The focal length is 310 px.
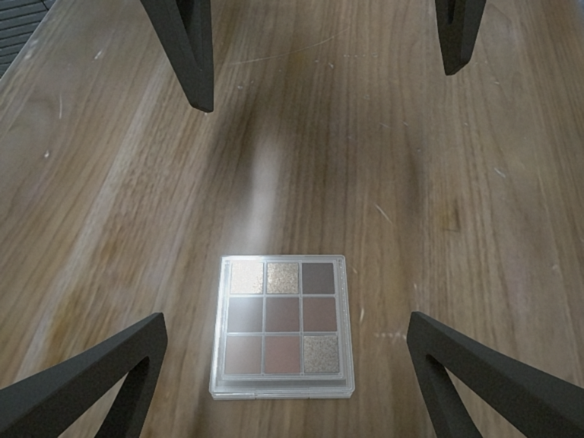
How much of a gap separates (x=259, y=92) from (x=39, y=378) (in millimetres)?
209

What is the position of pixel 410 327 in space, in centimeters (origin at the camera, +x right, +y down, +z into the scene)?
(4.3, 4.0, 11.2)

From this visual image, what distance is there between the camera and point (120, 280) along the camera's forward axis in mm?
171

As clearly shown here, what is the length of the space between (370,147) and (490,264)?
103 mm

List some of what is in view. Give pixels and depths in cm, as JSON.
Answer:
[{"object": "eyeshadow palette", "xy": [270, 322], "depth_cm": 15.4}]

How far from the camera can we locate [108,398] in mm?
150

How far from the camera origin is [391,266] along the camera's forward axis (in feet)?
0.590

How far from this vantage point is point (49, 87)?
222 millimetres

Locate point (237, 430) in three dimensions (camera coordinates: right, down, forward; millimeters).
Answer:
(-26, 101, 146)

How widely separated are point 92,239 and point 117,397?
11.8 cm

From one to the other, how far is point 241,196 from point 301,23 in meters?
0.168

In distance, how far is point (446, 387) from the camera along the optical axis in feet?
0.312

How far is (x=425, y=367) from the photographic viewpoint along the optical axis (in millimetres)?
100

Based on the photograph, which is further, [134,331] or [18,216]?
[18,216]

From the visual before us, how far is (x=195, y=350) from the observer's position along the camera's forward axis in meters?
0.159

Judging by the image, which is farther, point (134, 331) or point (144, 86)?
point (144, 86)

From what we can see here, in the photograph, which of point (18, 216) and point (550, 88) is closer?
point (18, 216)

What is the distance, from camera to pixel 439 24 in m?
0.112
